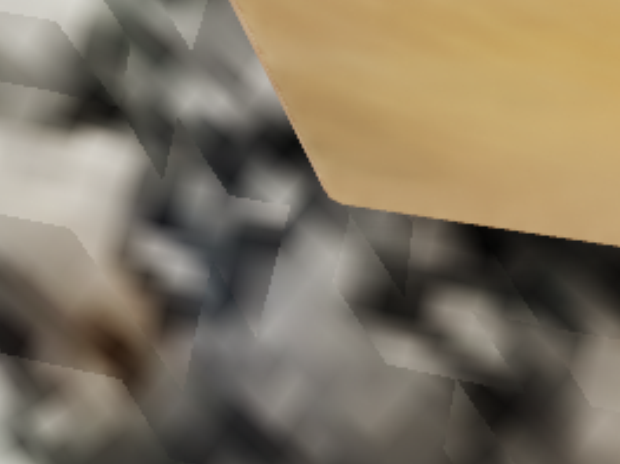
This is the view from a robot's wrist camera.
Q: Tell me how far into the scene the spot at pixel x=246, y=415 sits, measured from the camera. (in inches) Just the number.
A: 6.9
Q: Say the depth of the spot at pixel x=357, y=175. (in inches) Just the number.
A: 5.5
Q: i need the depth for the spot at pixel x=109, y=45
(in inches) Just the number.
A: 7.2
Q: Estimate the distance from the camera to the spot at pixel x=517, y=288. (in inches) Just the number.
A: 6.7
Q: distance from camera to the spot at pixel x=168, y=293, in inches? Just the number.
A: 7.0
